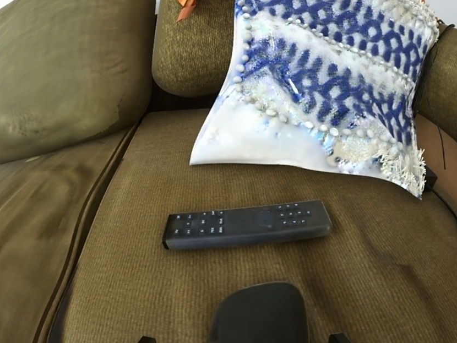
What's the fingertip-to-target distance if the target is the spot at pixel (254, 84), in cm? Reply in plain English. The straight-line distance between the gripper tips and the spot at pixel (254, 84) is 28.4 cm.
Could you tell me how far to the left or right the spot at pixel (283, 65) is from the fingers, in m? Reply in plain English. Compared with the fingertips, the spot at pixel (283, 65) sits off to the side by 0.059 m right.
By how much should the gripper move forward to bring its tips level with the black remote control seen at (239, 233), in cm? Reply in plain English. For the fingertips to be even with the black remote control seen at (239, 233), the arm must advance 12.1 cm.
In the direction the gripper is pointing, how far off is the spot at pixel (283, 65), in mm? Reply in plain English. The gripper's remaining advance to be level with the spot at pixel (283, 65) is 163 mm.
